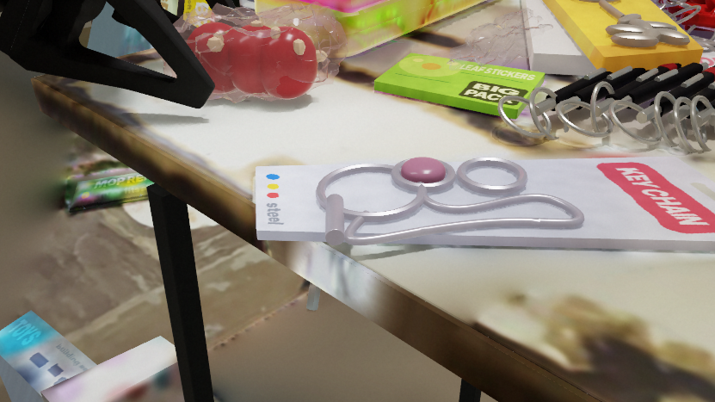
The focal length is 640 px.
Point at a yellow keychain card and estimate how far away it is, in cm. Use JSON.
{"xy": [606, 30], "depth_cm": 32.2}
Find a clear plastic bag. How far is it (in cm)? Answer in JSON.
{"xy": [301, 52], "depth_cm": 28.0}
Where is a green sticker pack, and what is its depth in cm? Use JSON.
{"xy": [425, 74], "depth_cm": 32.0}
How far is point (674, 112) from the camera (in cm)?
25.6
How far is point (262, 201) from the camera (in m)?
0.219
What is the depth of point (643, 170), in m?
0.237
